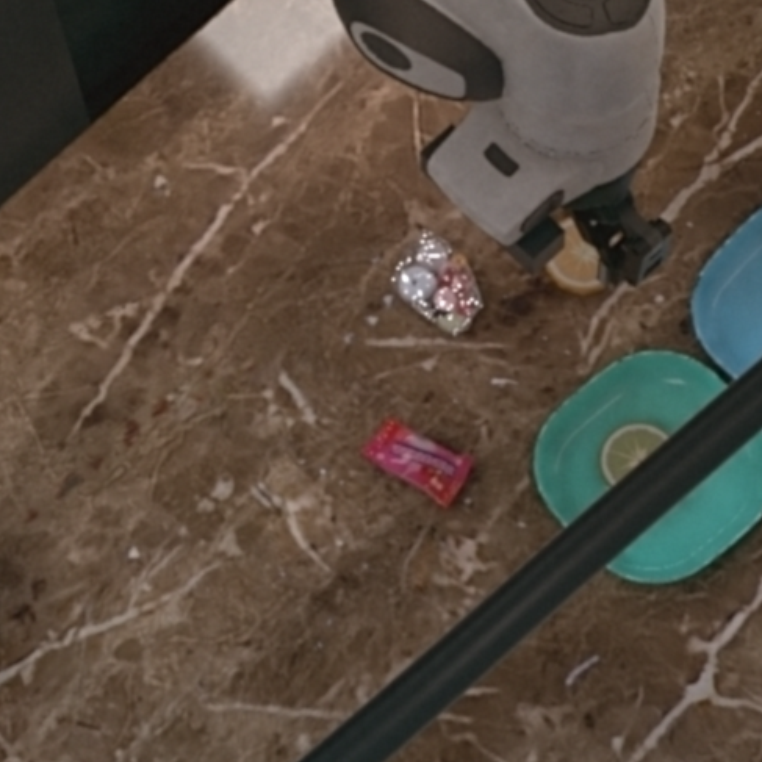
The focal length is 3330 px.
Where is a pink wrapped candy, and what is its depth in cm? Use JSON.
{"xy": [404, 454], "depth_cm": 202.0}
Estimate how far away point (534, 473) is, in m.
2.029
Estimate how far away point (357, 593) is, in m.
2.006
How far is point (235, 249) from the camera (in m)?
2.082
